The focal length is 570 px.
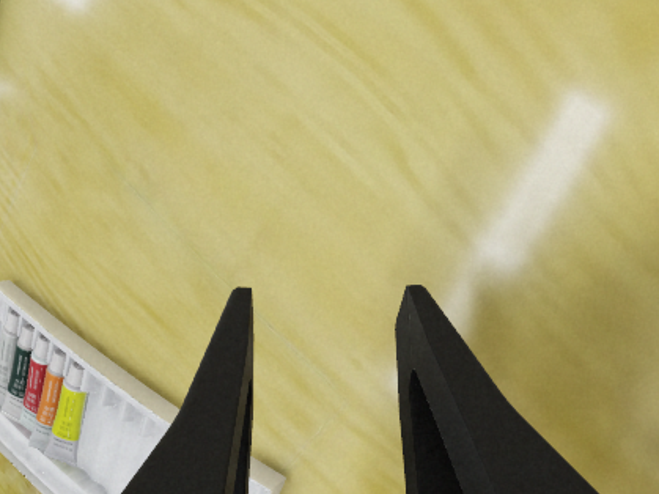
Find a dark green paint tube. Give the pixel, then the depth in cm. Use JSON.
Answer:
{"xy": [13, 392], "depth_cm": 26.6}

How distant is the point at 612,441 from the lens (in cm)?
17.0

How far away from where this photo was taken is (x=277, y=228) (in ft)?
0.691

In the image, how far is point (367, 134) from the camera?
0.193 meters

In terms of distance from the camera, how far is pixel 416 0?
0.181m

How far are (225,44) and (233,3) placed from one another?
0.017 meters

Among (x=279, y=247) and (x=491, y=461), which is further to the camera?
(x=279, y=247)

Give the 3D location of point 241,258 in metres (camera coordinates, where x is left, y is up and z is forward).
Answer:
(0.034, -0.005, 0.218)

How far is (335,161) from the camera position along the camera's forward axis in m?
0.199

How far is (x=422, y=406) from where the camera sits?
0.098 m

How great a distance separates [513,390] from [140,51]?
0.660 ft

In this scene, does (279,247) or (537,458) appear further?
(279,247)

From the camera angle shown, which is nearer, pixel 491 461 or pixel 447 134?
pixel 491 461

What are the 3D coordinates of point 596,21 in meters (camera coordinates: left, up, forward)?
(-0.087, 0.069, 0.159)

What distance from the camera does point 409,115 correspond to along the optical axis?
18.7 centimetres

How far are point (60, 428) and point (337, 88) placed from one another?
0.207m

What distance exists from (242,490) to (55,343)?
0.641 feet

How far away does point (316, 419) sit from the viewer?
21.2 centimetres

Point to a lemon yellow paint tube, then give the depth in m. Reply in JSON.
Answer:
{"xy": [63, 428], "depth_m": 0.252}
